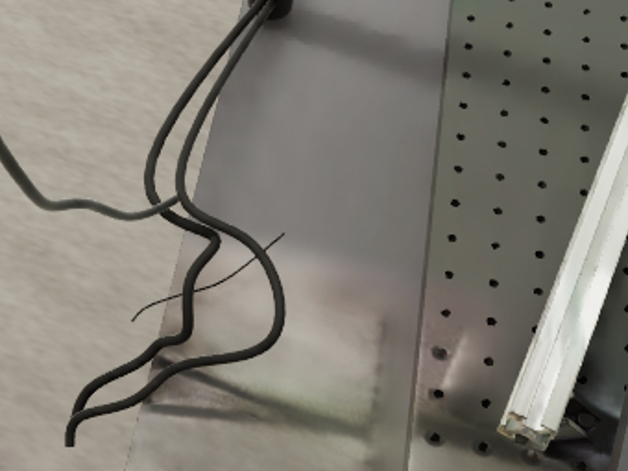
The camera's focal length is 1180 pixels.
1. Need depth of the surface at (102, 287) from the camera. Roughly is fine. Answer in a sentence.
From the lens, the surface at (102, 287) is about 62 inches away.
2. depth of the hanging cord @ (248, 351)
Roughly is fine. Answer in a sentence.
In this image, the depth of the hanging cord @ (248, 351) is roughly 23 inches.
3. Along the viewing direction, how far away is the surface at (529, 379)? Roughly is fine. Answer in a sentence.
From where the picture was taken, the surface at (529, 379) is about 24 inches away.
4. Judging from the image, how far is the surface at (529, 379) from the hanging cord @ (248, 351)? Roughly is fine. Answer in a sentence.
A string stretched from the surface at (529, 379) to the hanging cord @ (248, 351) would measure 6 inches.
